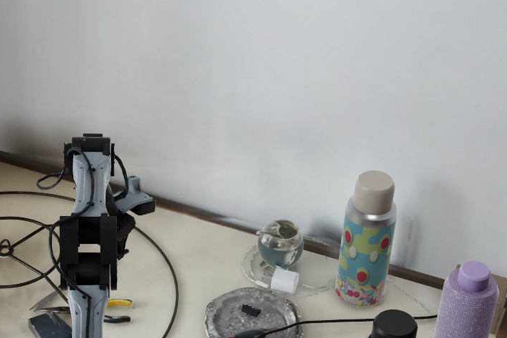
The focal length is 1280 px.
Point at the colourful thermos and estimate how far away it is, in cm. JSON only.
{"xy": [371, 265], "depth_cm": 236.2}
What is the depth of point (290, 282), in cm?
242.8
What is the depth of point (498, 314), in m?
2.37
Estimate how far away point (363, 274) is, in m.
2.37
